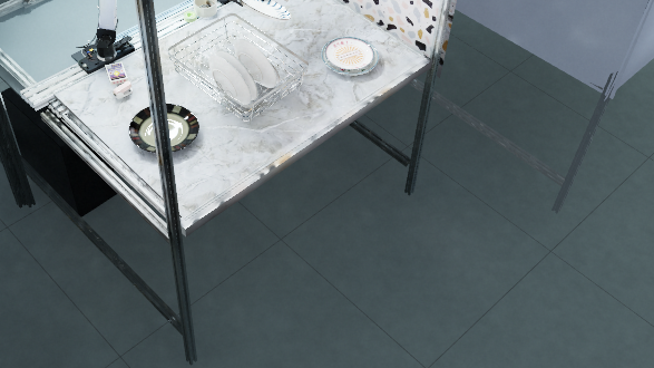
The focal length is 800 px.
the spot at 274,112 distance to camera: 8.9 feet
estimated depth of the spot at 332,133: 8.9 feet
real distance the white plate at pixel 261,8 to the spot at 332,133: 1.6 feet
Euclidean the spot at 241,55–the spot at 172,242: 2.3 feet
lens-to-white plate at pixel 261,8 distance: 8.8 feet
